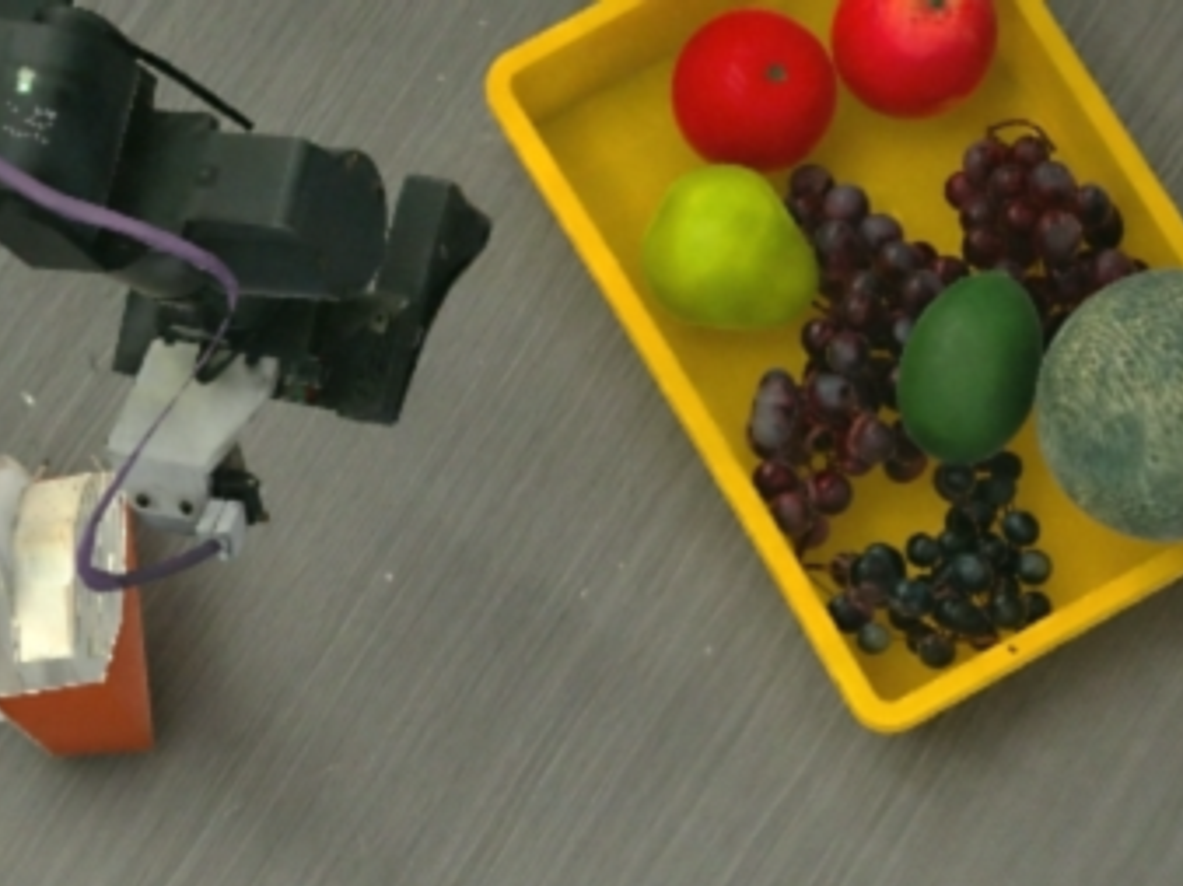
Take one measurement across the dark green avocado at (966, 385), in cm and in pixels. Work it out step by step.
Physical size ≈ 8.8 cm
Edges: (950, 465), (989, 273)
Apparent size = √((989 - 950)² + (465 - 273)²) = 196 px
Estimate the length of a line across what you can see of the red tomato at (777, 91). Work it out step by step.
Physical size ≈ 7.6 cm
Edges: (672, 91), (835, 91)
Apparent size = 835 - 672 = 163 px
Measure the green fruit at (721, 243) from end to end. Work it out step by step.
Physical size ≈ 7.8 cm
Edges: (698, 168), (748, 329)
Apparent size = √((748 - 698)² + (329 - 168)²) = 169 px
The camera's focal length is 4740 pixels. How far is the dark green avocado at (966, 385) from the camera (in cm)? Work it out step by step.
Distance = focal length × physical size / apparent size = 4740 × 8.8 / 196 = 212.8 cm
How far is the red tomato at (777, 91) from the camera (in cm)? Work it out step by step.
Distance = focal length × physical size / apparent size = 4740 × 7.6 / 163 = 221.0 cm
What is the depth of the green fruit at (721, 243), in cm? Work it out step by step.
Distance = focal length × physical size / apparent size = 4740 × 7.8 / 169 = 218.8 cm
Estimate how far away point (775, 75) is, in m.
2.202
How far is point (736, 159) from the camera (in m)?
2.224
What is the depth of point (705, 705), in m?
2.205
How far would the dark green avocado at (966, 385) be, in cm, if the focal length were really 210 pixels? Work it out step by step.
Distance = focal length × physical size / apparent size = 210 × 8.8 / 196 = 9.4 cm
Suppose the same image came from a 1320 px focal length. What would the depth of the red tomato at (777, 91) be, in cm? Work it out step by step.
Distance = focal length × physical size / apparent size = 1320 × 7.6 / 163 = 61.5 cm
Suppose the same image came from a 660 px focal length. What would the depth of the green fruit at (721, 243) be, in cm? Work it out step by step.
Distance = focal length × physical size / apparent size = 660 × 7.8 / 169 = 30.5 cm
